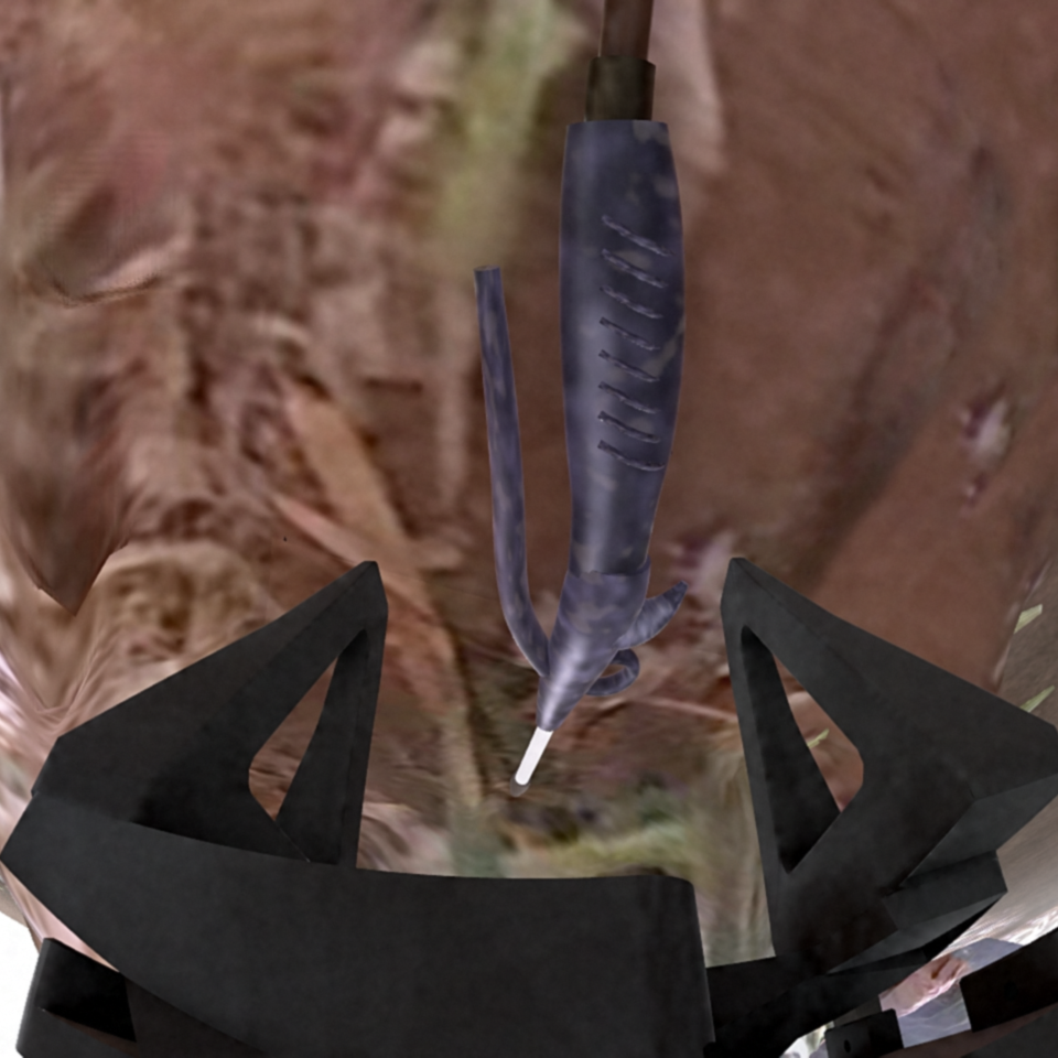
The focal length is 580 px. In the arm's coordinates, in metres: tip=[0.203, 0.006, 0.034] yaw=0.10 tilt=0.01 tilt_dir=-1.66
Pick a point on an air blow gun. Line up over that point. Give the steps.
Air blow gun: at (630, 392)
Spot straight below the gripper: (553, 458)
Error right in the picture ≈ 0.018 m
Error up in the picture ≈ 0.030 m
Picture right, in the arm's axes = (cos(yaw), sin(yaw)) = (cos(0.10), sin(0.10)) = (0.995, 0.100)
Picture up, in the arm's axes = (-sin(yaw), cos(yaw)) = (-0.100, 0.995)
Move = error right × picture right + error up × picture up = 0.018 × (0.995, 0.100) + 0.030 × (-0.100, 0.995) = (0.015, 0.032) m
New position = tip + move = (0.203, 0.006) + (0.015, 0.032) = (0.218, 0.038) m
Length of the move = √(0.015² + 0.032²) = 0.035 m
Lined up before moving (within 0.02 m)? 0.035 ≥ 0.02, so no
